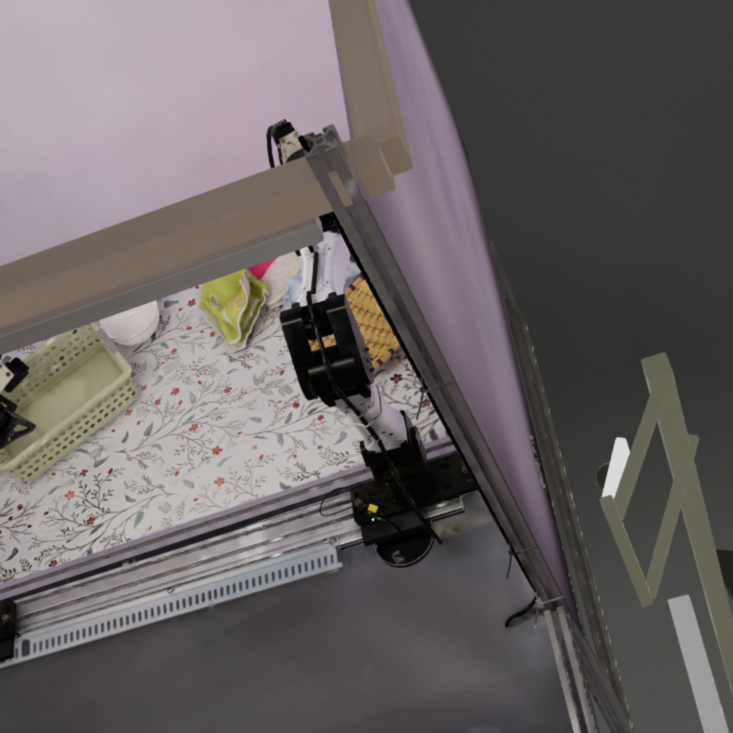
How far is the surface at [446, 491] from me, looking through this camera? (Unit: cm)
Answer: 196
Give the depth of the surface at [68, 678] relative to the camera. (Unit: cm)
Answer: 201
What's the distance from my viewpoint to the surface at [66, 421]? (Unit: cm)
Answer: 222
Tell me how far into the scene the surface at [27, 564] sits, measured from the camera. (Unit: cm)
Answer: 218
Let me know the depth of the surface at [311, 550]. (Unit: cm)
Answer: 201
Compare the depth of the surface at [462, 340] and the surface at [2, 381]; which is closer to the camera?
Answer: surface at [462, 340]
